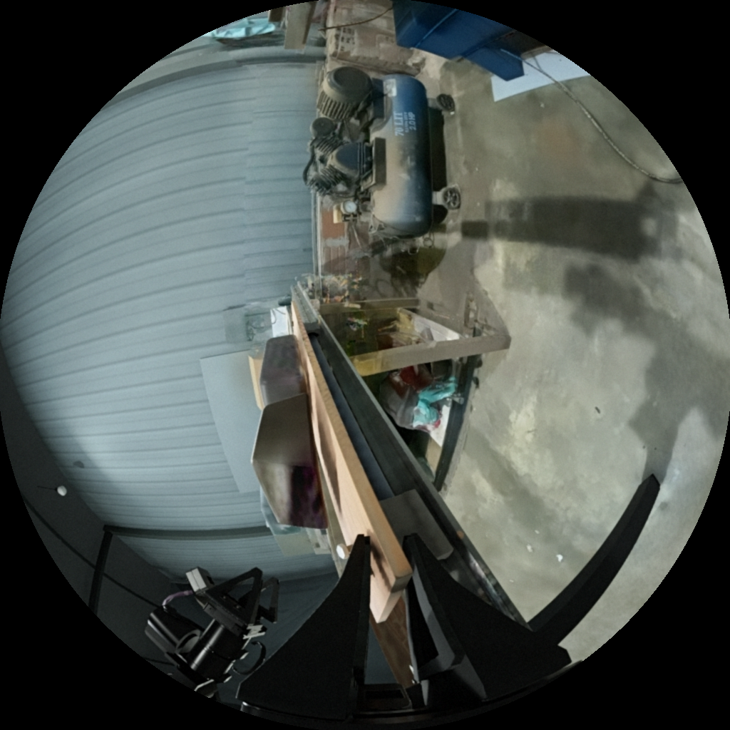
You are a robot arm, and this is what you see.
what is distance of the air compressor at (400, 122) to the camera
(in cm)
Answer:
Approximately 76.0 centimetres
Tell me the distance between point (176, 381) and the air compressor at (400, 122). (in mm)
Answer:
Approximately 1991 millimetres
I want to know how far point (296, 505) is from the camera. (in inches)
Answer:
Approximately 6.1 inches
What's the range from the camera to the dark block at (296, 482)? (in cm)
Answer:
Approximately 14.2 centimetres
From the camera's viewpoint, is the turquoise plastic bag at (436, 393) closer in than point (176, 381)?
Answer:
Yep
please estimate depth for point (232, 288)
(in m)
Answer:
Approximately 1.321 metres
